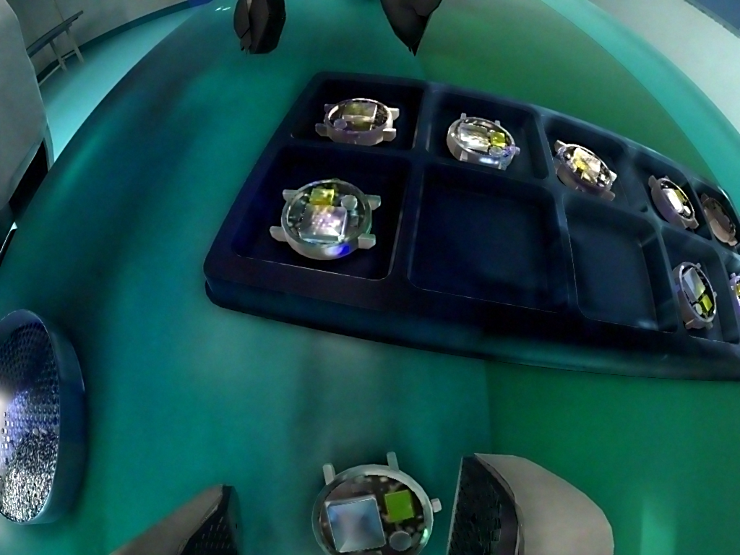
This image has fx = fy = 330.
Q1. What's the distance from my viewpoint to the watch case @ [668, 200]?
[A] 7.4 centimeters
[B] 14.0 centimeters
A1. [B] 14.0 centimeters

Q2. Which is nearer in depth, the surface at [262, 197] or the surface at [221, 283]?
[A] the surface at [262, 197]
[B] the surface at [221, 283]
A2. [B] the surface at [221, 283]

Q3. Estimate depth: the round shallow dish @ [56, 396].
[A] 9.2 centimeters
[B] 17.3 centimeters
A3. [A] 9.2 centimeters

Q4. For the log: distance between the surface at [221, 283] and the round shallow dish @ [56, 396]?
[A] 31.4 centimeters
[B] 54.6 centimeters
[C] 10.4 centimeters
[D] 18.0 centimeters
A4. [C] 10.4 centimeters

